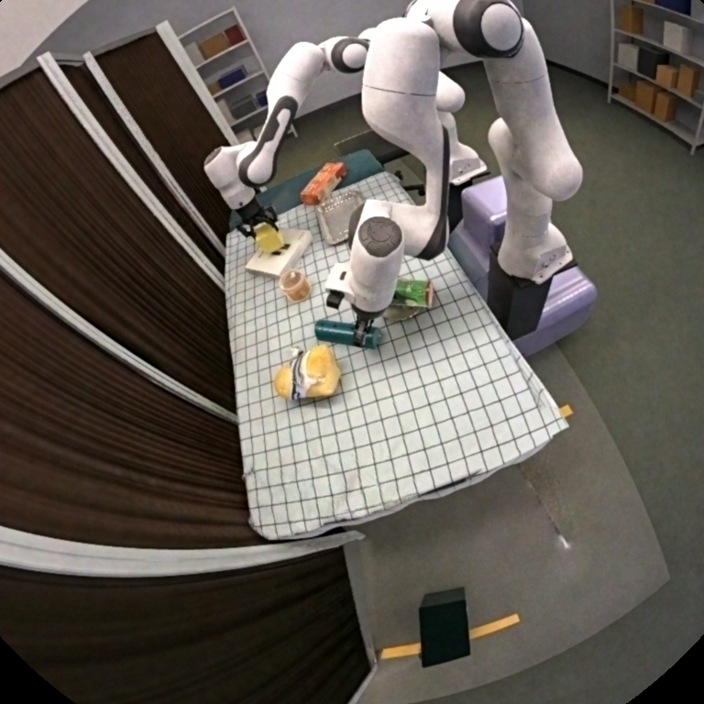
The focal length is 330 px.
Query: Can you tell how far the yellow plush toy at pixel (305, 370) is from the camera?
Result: about 27.5 inches
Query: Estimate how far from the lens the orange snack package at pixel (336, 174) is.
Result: about 46.2 inches
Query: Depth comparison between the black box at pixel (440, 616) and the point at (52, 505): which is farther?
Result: the black box at pixel (440, 616)
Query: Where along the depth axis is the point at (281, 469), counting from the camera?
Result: about 29.0 inches
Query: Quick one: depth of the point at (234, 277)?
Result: about 44.0 inches
